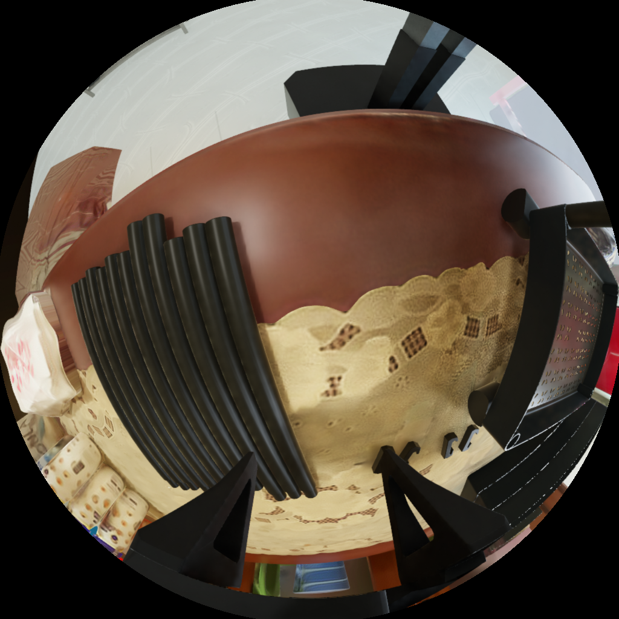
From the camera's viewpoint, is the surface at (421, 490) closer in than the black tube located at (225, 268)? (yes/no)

Yes.

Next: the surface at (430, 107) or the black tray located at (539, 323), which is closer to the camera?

The black tray located at (539, 323).

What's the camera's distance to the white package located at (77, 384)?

14.2 cm.

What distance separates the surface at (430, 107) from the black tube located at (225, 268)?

95.5 cm.

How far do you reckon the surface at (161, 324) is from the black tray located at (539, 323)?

26.0 cm.

